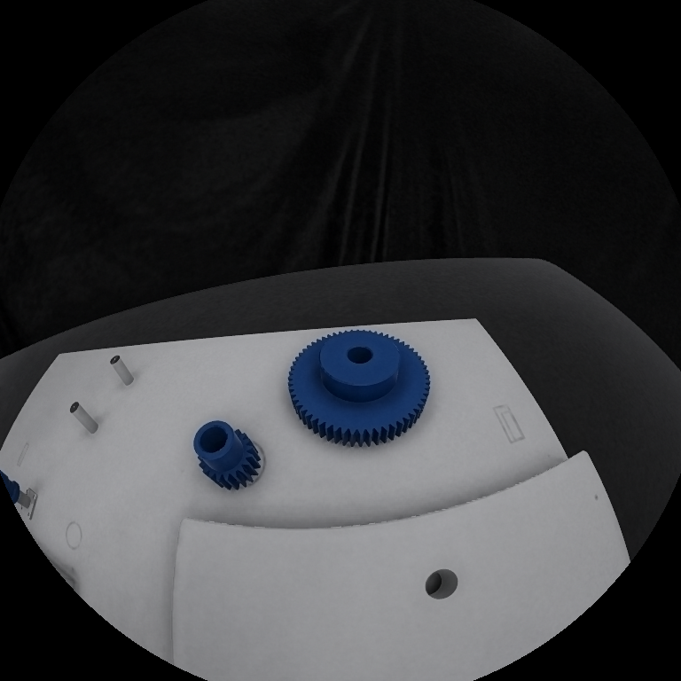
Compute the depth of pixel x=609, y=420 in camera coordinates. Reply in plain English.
Pixel x=609, y=420 appears at a camera distance of 8.5cm.
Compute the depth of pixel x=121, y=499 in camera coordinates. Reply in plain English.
Pixel x=121, y=499 appears at a camera distance of 6.3cm.
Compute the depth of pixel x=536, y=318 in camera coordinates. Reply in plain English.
Pixel x=536, y=318 appears at a camera distance of 16.9cm.
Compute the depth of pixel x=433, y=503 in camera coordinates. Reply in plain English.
Pixel x=433, y=503 appears at a camera distance of 7.1cm.
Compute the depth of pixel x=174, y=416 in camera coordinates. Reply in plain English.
Pixel x=174, y=416 appears at a camera distance of 10.1cm.
